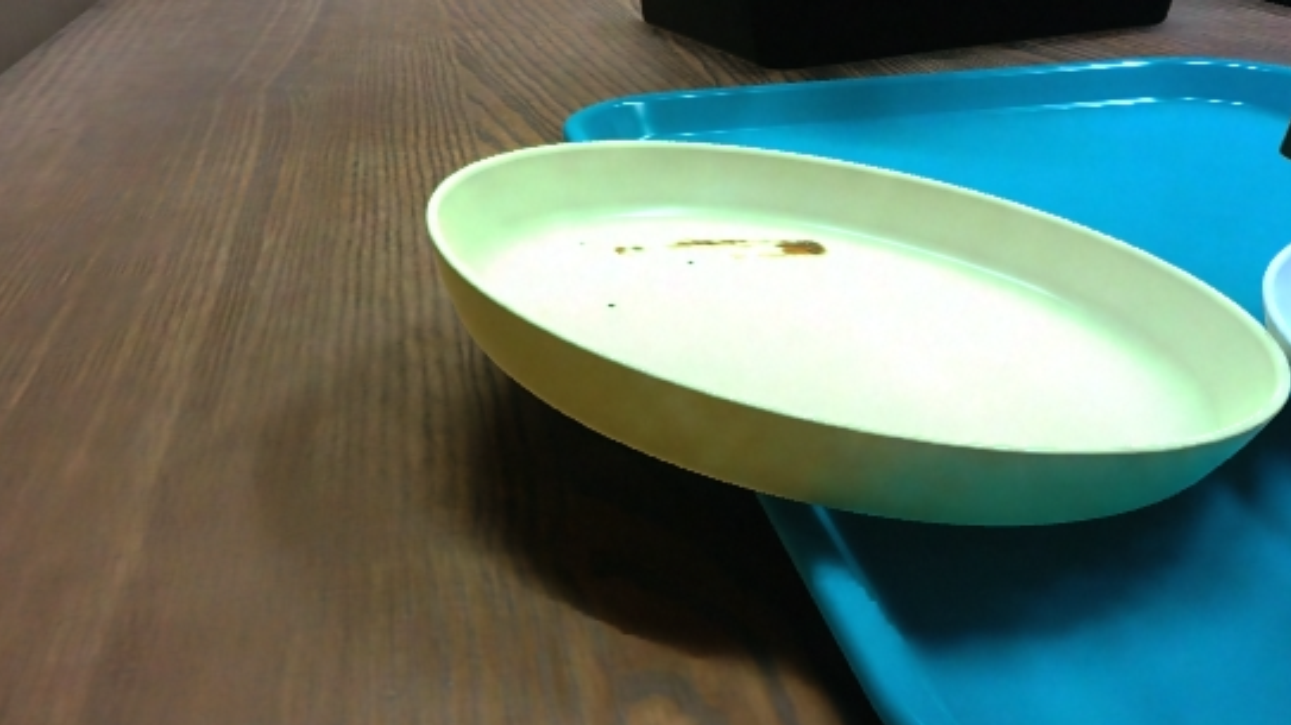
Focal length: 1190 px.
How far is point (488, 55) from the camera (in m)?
0.66
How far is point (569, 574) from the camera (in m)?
0.23
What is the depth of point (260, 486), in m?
0.26
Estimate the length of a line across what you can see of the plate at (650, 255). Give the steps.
Physical span ≈ 17.7 cm
Edges: (430, 243), (1262, 428)
Span in pixels = √((1262 − 430)² + (428 − 243)²) = 852 px
